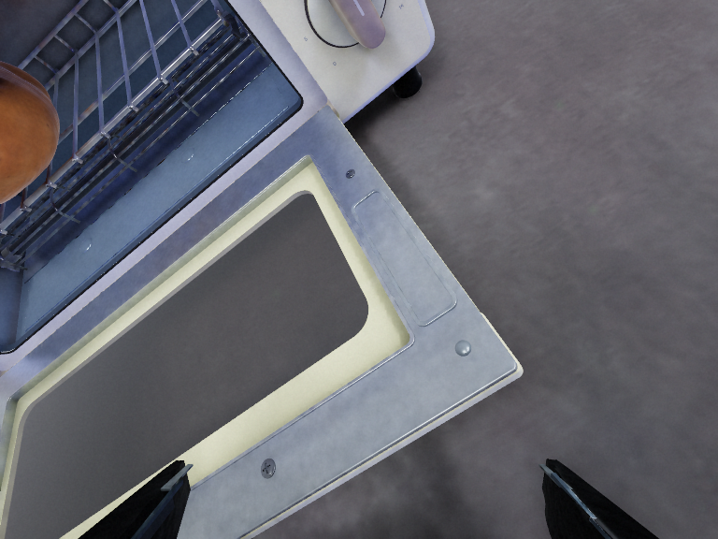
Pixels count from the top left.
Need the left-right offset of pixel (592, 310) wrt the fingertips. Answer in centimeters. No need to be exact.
right by 9 centimeters
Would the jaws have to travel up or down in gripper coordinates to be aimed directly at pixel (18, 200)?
up
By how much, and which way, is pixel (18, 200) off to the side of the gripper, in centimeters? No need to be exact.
left by 31 centimeters
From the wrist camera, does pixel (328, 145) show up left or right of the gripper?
left
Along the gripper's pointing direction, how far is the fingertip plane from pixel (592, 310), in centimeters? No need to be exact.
6 centimeters
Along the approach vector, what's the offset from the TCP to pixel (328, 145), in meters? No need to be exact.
0.12 meters
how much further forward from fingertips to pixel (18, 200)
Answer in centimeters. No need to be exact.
27 centimeters
